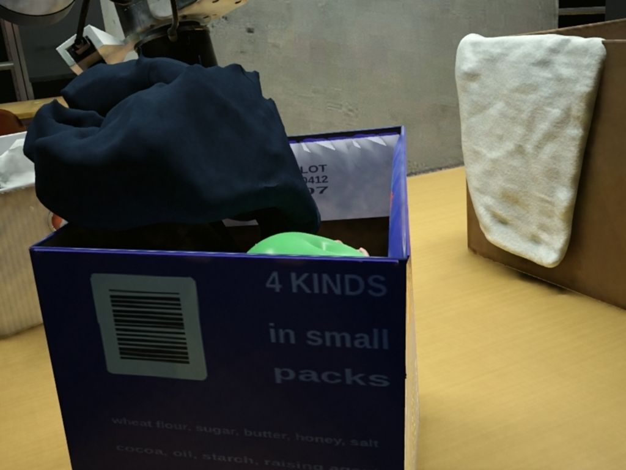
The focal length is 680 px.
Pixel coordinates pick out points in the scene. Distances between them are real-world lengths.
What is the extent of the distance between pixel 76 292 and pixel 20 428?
350 millimetres

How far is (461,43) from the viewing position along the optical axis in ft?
2.60

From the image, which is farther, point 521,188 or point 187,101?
point 521,188

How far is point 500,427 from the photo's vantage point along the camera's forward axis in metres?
0.53

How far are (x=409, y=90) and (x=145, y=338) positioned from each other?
1.03m

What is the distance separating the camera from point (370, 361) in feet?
0.88

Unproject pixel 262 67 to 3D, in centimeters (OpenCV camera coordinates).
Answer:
(-8.2, -27.2, 111.4)

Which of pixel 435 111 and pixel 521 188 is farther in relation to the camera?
pixel 435 111

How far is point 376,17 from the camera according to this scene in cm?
118.3

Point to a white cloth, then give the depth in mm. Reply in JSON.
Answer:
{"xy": [504, 105], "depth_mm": 738}

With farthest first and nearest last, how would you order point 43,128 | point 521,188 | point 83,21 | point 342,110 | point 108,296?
point 342,110 > point 521,188 > point 83,21 > point 43,128 > point 108,296

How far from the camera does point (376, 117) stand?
1.23 metres

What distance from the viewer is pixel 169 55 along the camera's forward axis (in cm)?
64.7

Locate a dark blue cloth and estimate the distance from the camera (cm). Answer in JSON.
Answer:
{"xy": [118, 164], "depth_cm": 28.3}

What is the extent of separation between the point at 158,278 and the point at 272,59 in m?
0.89

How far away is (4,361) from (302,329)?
53.7cm

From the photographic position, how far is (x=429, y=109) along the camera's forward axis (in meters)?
1.28

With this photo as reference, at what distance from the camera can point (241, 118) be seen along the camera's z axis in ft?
1.06

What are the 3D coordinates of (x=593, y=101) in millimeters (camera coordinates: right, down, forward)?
(271, -129, 663)
